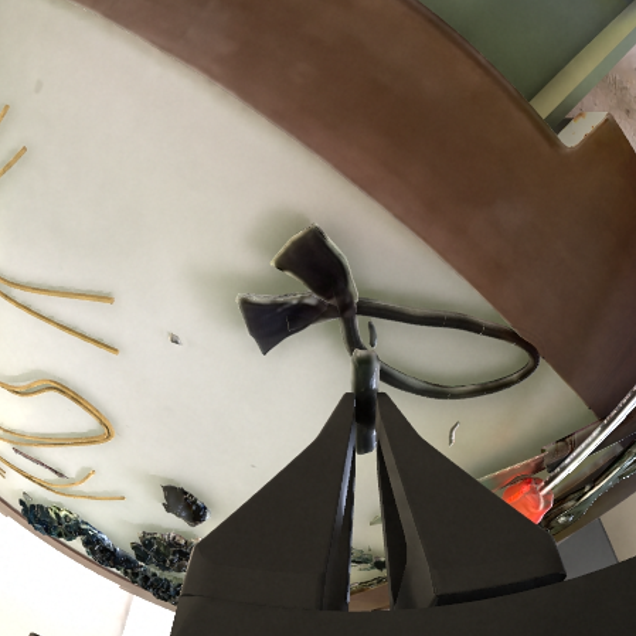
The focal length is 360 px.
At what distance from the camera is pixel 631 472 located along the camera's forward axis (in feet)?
0.540

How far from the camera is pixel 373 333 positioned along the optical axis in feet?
0.480

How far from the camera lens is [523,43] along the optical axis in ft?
0.395

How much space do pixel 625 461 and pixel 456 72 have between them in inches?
9.46

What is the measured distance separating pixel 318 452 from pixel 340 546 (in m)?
0.035

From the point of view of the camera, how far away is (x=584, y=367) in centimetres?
13.8

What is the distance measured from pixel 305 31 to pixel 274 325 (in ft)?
0.349

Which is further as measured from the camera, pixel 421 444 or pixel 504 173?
pixel 504 173

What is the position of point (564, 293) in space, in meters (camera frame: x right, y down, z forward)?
(0.100, -0.010, 0.122)

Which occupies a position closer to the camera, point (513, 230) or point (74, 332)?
point (513, 230)

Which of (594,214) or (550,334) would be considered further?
(550,334)

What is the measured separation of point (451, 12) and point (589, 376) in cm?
19.3

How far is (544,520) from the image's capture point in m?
0.194

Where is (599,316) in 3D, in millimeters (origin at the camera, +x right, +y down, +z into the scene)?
(124, -1, 125)

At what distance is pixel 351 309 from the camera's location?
13.3cm

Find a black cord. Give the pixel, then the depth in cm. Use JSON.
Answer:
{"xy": [269, 325], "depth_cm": 13.9}

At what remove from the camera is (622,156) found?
0.091 metres

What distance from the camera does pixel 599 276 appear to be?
0.116m
